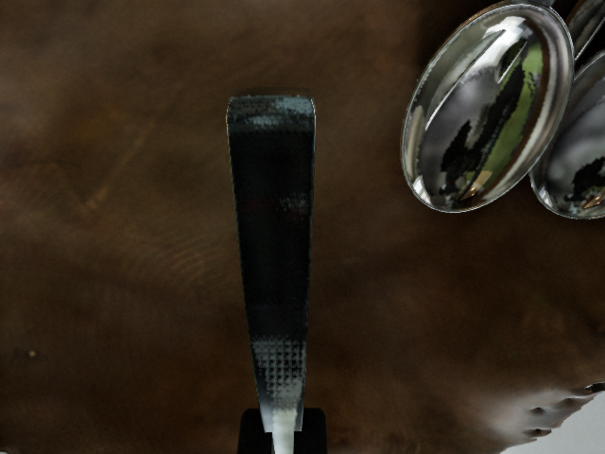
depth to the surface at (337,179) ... 6 in
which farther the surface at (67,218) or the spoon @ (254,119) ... the surface at (67,218)
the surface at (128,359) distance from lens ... 7 in
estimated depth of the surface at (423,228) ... 6 in
